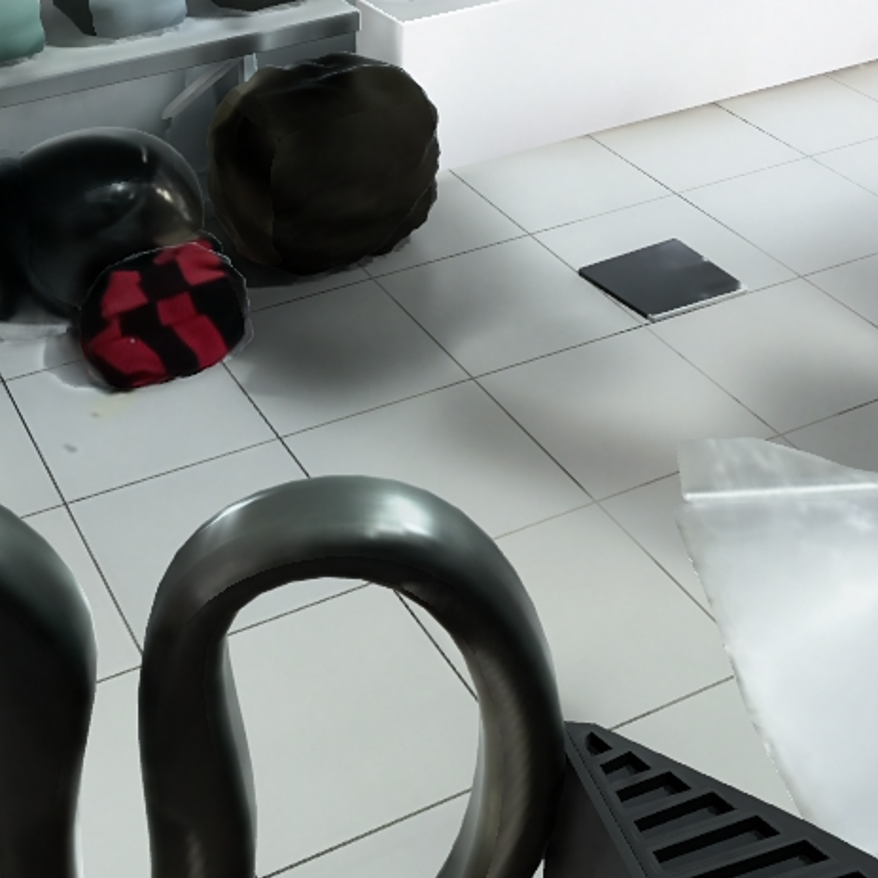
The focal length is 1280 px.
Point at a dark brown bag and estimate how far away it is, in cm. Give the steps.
Position in the image: (318, 159)
Edges: (208, 185), (438, 141)
Apparent span = √((438 − 208)² + (185 − 141)²) = 234 px
Real span ≈ 37.5 cm
Depth = focal length × real span ÷ apparent span = 1280 × 37.5 ÷ 234 = 205.1 cm
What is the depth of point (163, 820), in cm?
12.1
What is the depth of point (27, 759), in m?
0.117
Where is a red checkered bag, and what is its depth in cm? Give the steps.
Position in the image: (182, 337)
Edges: (79, 336), (245, 294)
Apparent span = √((245 − 79)² + (336 − 294)²) = 171 px
Real span ≈ 24.8 cm
Depth = focal length × real span ÷ apparent span = 1280 × 24.8 ÷ 171 = 185.6 cm
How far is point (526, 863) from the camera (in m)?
0.124
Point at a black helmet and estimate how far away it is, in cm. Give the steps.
Position in the image: (118, 216)
Edges: (30, 245), (175, 150)
Apparent span = √((175 − 30)² + (245 − 150)²) = 173 px
Real span ≈ 26.8 cm
Depth = focal length × real span ÷ apparent span = 1280 × 26.8 ÷ 173 = 198.3 cm
